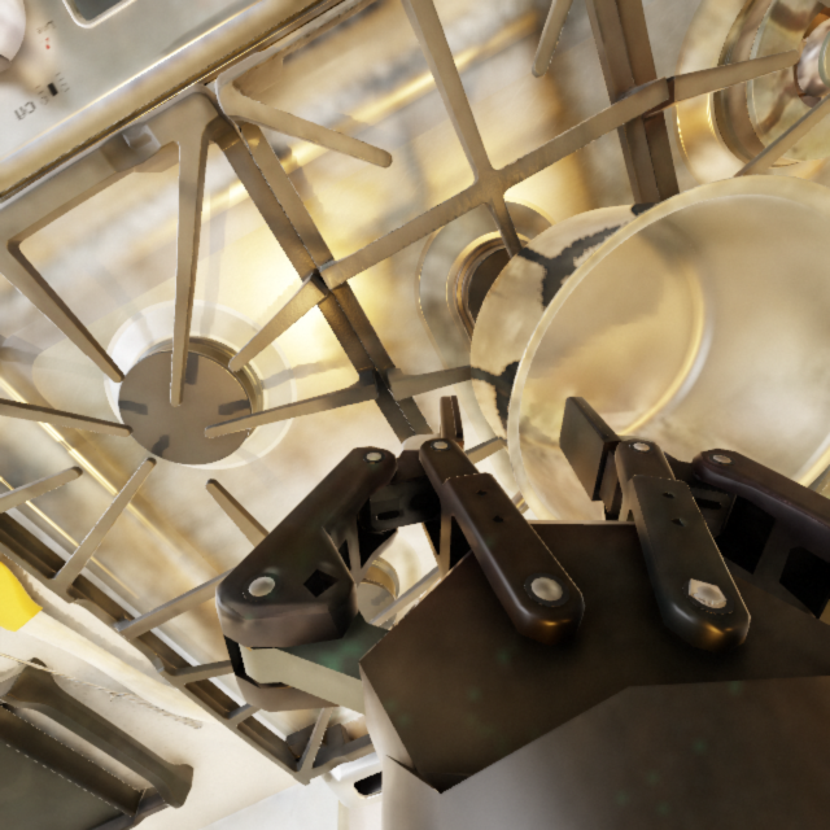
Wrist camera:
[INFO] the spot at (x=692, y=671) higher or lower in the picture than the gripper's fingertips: Lower.
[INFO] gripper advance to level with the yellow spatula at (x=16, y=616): 0.080 m.
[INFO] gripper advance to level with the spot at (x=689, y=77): 0.136 m.
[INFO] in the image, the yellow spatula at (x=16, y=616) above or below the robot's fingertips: Below.
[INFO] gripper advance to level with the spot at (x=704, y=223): 0.094 m.
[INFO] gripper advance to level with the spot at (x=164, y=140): 0.091 m.
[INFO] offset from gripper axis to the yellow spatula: 0.349 m left, 0.212 m down.
